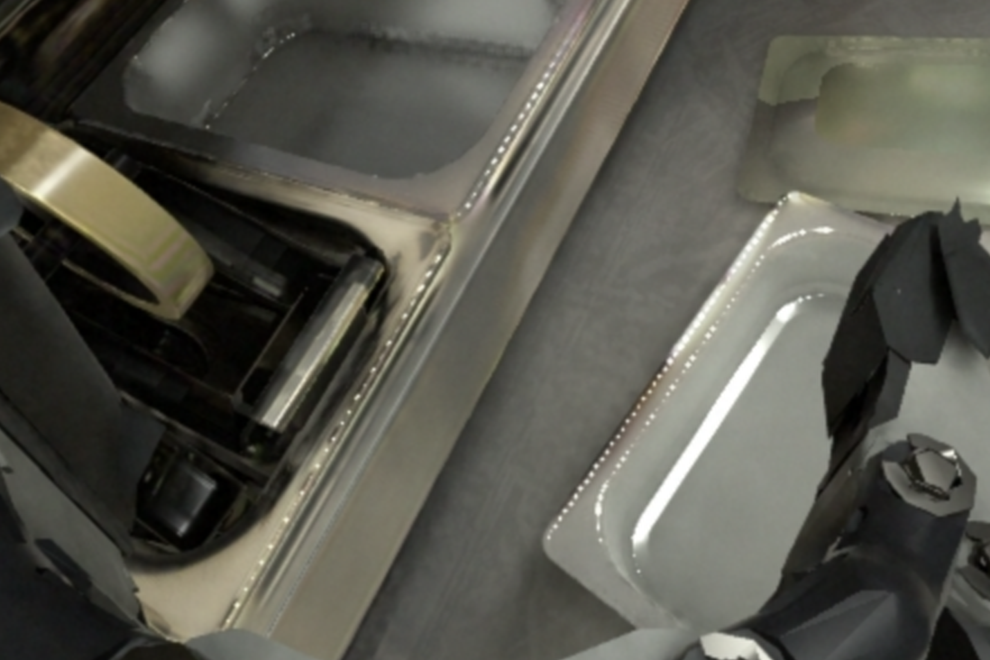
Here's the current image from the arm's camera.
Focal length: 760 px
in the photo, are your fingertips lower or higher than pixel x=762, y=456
The fingertips are higher in the photo.
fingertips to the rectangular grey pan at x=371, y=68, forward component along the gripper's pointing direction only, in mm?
That'd be 305 millimetres.
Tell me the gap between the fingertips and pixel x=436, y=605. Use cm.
The gap is 40.0 centimetres.
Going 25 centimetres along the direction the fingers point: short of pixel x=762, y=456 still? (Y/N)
N
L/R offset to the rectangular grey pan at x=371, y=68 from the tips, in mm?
Best guess: 59 millimetres left.
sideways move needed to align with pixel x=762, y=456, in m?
About 0.174 metres right.
